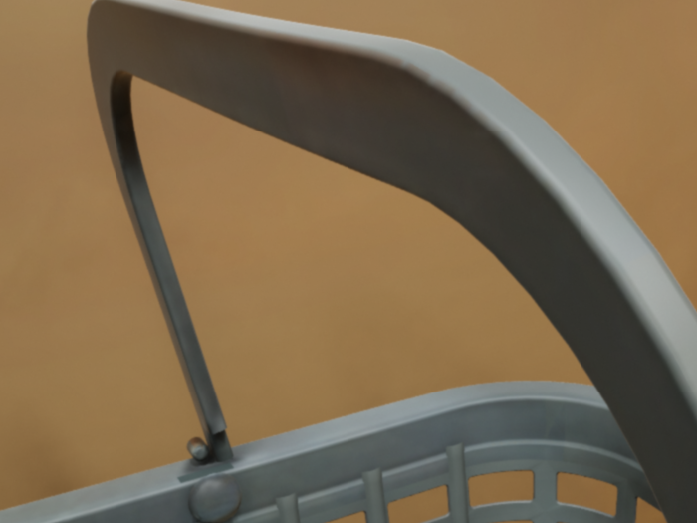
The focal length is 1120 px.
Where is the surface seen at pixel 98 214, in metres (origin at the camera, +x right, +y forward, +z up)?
(-0.101, 0.459, 0.019)

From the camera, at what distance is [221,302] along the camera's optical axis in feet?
1.607

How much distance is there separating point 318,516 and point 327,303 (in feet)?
0.385

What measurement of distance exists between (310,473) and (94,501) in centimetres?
7.9

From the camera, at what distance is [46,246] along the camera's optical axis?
454mm

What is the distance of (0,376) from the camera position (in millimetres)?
461

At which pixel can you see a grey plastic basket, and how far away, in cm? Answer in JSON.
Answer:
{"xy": [333, 92], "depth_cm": 17.2}

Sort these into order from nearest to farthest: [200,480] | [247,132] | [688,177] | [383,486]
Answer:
[200,480] → [383,486] → [247,132] → [688,177]

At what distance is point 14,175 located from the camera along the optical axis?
44.2 centimetres

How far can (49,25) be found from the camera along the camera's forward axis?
0.433m

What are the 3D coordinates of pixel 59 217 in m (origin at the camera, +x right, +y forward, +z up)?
(-0.115, 0.453, 0.017)

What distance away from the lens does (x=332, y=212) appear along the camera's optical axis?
0.499 m

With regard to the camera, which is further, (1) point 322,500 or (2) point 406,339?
(2) point 406,339

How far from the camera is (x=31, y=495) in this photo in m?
0.479

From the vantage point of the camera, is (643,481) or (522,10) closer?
(643,481)

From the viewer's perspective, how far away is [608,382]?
0.127m

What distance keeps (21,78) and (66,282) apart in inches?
3.28

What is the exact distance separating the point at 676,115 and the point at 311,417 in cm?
23.7
